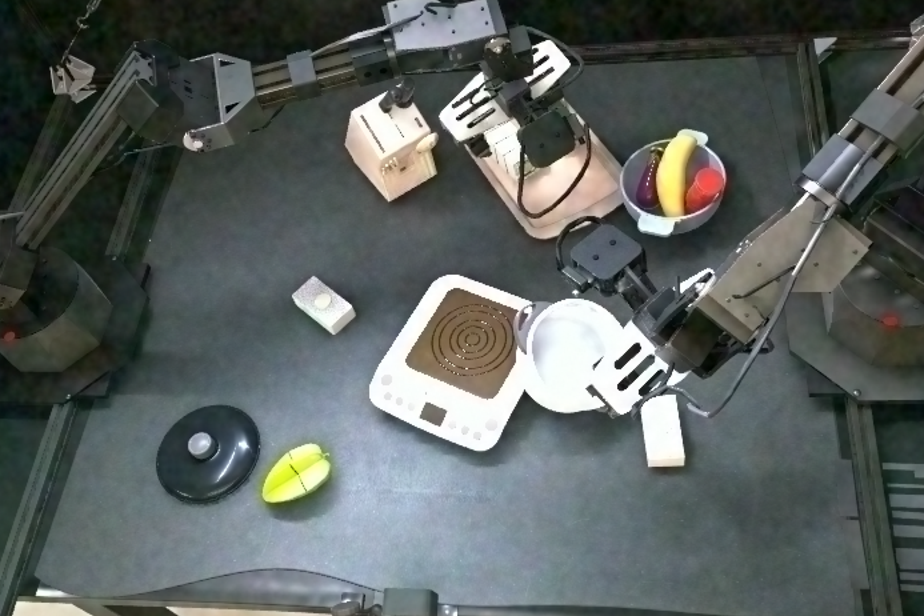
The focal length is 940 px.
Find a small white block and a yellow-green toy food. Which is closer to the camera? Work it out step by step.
Small white block: pixel (330, 302), depth ≈ 109.0 cm
Yellow-green toy food: pixel (308, 462), depth ≈ 96.3 cm
Depths: 96.3 < 109.0
Closer: yellow-green toy food
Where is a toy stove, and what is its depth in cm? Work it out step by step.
Position in the image: (454, 322)
Endpoints: (425, 430), (495, 289)
Apparent span = √((495 - 425)² + (430 - 289)²) = 157 px
Actual span ≈ 17.9 cm
Distance from the camera = focal length × actual span / apparent span = 940 × 17.9 / 157 = 107.2 cm
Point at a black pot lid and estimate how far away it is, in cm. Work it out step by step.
Position in the image: (227, 446)
Endpoints: (168, 493), (247, 414)
Apparent span = √((247 - 168)² + (493 - 414)²) = 112 px
Actual span ≈ 11.5 cm
Distance from the camera = focal length × actual span / apparent span = 940 × 11.5 / 112 = 96.5 cm
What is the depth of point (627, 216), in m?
1.127
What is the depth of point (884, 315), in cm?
89.6
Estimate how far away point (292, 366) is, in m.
1.078
